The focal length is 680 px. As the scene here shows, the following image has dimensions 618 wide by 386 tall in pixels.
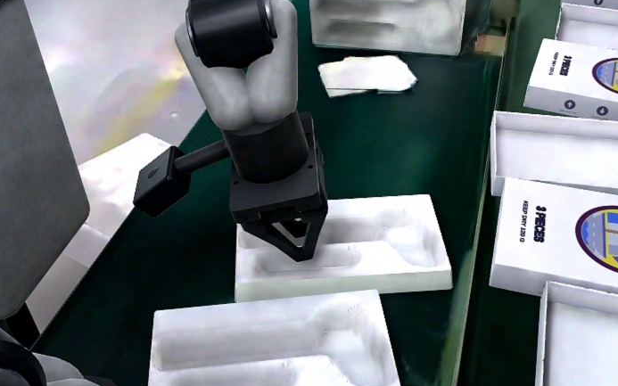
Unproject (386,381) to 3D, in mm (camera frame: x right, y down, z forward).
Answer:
(56, 138, 492)

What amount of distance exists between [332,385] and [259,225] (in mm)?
127

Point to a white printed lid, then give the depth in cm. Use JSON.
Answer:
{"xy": [570, 218], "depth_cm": 56.4}

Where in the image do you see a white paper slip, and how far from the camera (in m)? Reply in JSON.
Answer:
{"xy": [358, 73], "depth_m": 0.817}

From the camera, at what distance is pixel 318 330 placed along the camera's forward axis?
20.58 inches

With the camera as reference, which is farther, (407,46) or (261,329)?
(407,46)

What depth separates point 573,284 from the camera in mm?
518

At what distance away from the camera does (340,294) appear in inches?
21.05

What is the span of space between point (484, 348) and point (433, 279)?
0.248ft

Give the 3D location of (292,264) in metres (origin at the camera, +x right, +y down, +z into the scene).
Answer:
(-0.014, 0.061, 0.579)

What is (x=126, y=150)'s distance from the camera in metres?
1.379

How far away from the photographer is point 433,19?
2.738ft

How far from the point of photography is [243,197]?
48.6 cm

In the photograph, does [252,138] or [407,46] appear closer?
[252,138]

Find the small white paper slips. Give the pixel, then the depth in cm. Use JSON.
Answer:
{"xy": [325, 68], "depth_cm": 83.2}

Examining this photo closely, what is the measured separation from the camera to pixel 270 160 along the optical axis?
0.477m

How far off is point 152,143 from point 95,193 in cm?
18.3

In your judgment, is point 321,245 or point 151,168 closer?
point 151,168

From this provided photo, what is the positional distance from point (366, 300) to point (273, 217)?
101 millimetres

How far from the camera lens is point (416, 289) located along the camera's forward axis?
22.13 inches
